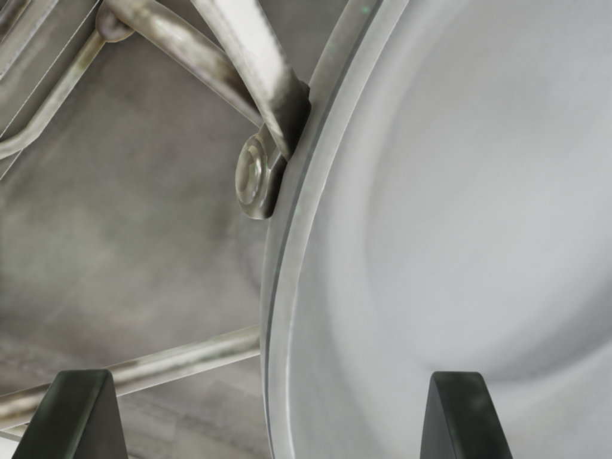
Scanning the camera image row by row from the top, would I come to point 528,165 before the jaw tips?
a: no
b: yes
b
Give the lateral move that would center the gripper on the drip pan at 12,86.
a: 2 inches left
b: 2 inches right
a
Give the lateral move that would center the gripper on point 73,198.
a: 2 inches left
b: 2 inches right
a
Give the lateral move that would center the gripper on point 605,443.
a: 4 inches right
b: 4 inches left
a
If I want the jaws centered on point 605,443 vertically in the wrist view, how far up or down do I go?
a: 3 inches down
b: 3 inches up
a
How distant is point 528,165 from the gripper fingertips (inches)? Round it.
4 inches
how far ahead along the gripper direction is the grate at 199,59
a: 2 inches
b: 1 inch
a
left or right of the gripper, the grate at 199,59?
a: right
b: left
b
